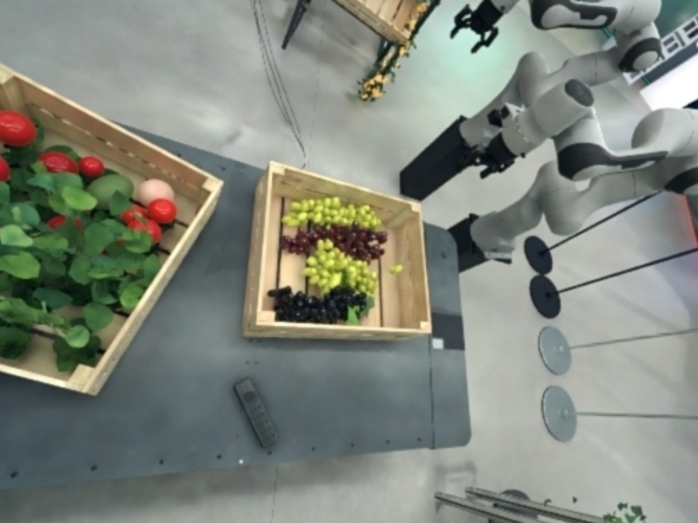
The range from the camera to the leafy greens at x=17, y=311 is 0.575 m.
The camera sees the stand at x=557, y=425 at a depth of 1.790 m.
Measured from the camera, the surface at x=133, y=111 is 1.412 m away.
